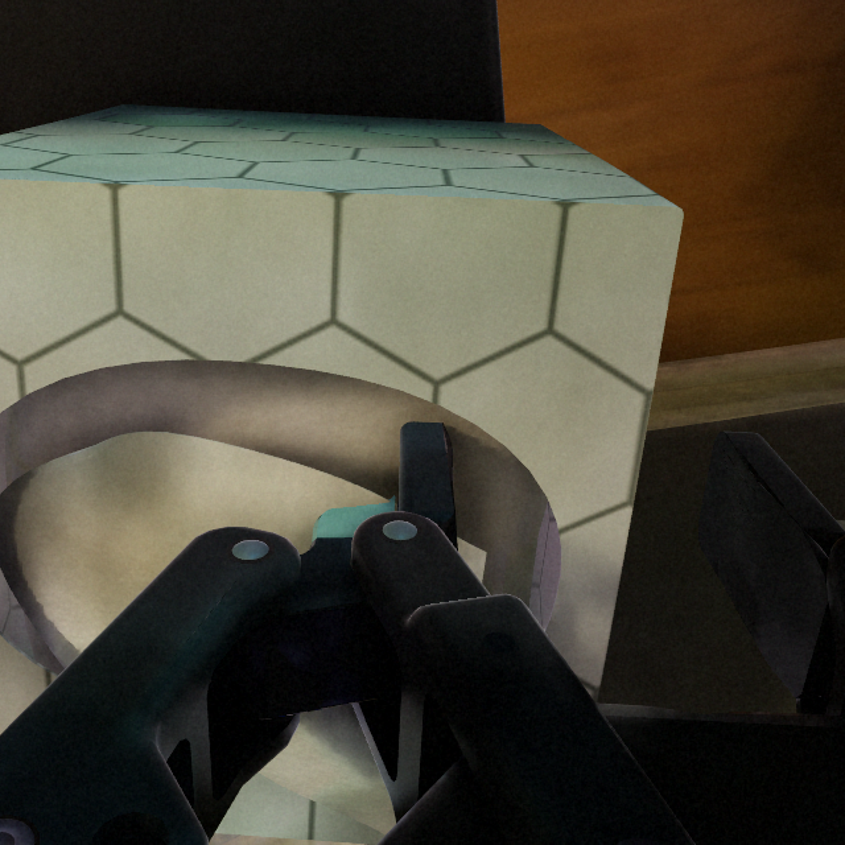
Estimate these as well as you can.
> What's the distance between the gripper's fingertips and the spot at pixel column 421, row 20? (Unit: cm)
12.6 centimeters
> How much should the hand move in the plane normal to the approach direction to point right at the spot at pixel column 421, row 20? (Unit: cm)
left by 2.6 centimeters, up by 7.3 centimeters
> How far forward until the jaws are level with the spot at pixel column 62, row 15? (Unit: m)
0.099 meters
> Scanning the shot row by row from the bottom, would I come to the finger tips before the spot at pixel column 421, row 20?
yes
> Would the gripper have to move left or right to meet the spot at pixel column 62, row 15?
left
